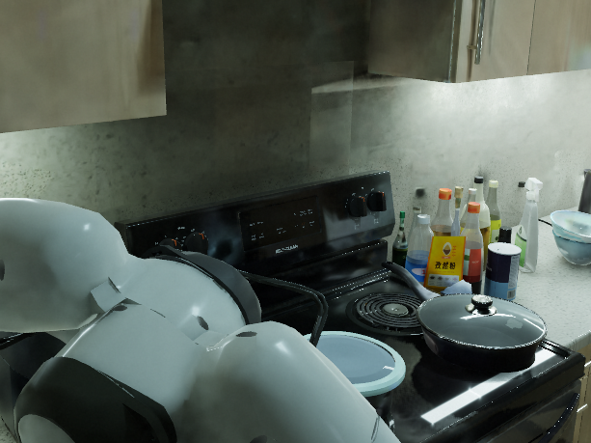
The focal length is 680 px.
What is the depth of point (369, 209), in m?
1.756
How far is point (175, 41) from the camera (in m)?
1.449
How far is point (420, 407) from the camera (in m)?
1.266
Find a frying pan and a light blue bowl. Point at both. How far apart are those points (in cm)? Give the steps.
Frying pan: pixel (492, 365), depth ≈ 134.4 cm
Light blue bowl: pixel (586, 237), depth ≈ 201.7 cm
Gap across the image ≈ 52.8 cm
Depth gap = 201.7 - 134.4 = 67.3 cm
Total distance = √(gap across the image² + depth gap²) = √(52.8² + 67.3²) = 85.5 cm
